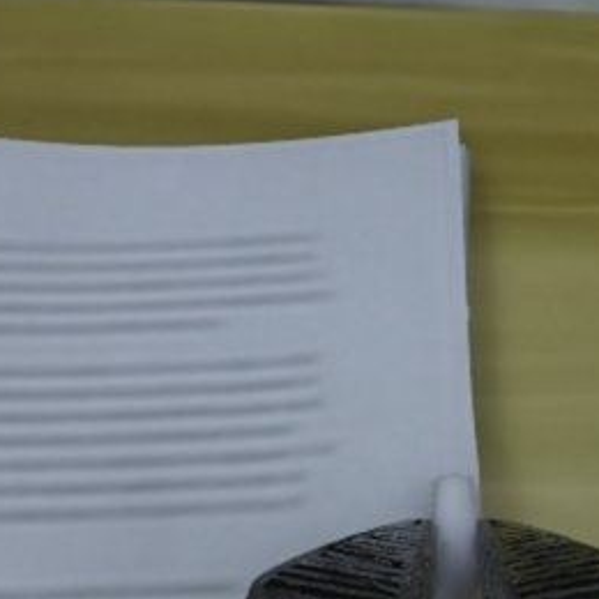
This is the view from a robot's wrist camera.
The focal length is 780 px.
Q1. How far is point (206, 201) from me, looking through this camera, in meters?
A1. The depth is 0.244m.

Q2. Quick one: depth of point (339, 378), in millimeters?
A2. I'd say 209mm.

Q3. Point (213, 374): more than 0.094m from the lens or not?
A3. yes

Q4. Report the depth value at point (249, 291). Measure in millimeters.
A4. Approximately 227mm.

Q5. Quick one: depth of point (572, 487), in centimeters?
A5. The camera is 20.8cm from point (572, 487).

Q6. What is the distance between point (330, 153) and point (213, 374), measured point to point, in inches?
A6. About 3.1in.

